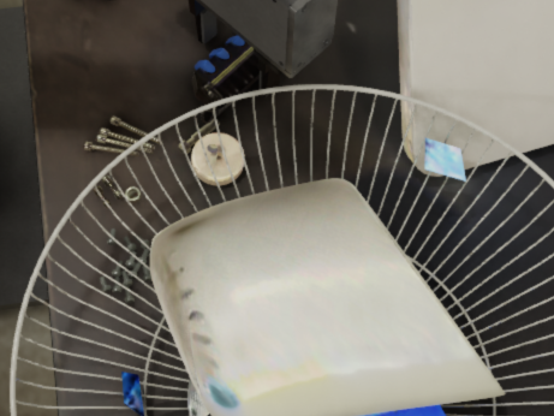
Operator: Given 70 centimetres, is the point at (31, 262) nearer the camera than that? Return a boolean.
Robot: false
Operator: Estimate the distance that separates the cream motor cover located at (308, 278) and the point at (23, 41). (in centimeters)
Robot: about 113.3 centimetres
Operator: Of the two, the cream motor cover located at (308, 278) and the point at (23, 41), which is closest to the camera?
Robot: the cream motor cover located at (308, 278)
Operator: Distance of the point at (388, 322) from the lens? (in centimeters)
Robot: about 77.1 centimetres
Operator: How far does the point at (454, 173) lie from the point of view of this shot? (in centimeters)
Robot: about 84.8 centimetres
Operator: Estimate the camera's range to the point at (440, 388). (in centimeters)
Robot: about 77.9 centimetres
Operator: Is the point at (85, 66) further away from the camera than the point at (13, 182)? Return a boolean.
Robot: false
Operator: what's the real distance the point at (454, 173) to the point at (440, 388)
(in centimeters)
Robot: about 16.2 centimetres
